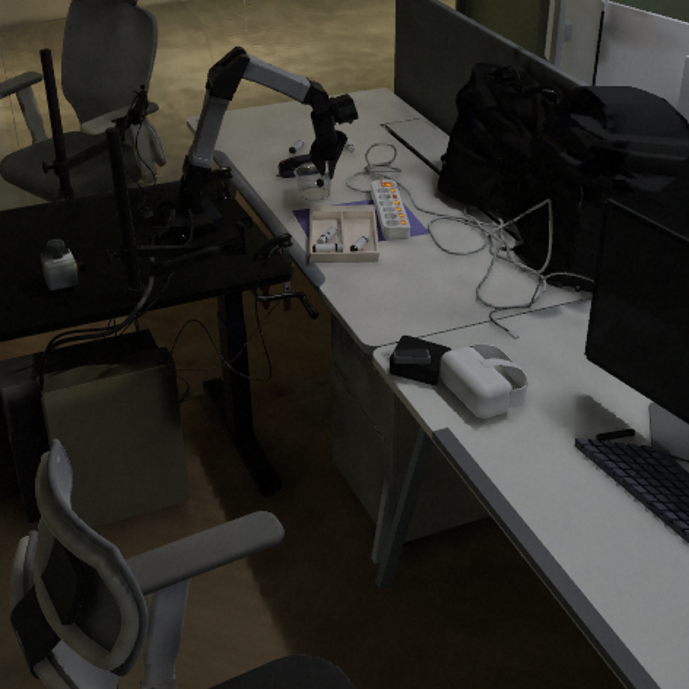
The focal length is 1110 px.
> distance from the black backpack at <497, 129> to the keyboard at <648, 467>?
About 4.0 ft
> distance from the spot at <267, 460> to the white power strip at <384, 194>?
About 2.8 ft
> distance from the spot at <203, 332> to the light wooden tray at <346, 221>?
About 3.5 ft
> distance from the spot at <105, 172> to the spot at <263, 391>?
About 3.7 ft
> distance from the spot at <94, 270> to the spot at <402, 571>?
About 3.7 ft
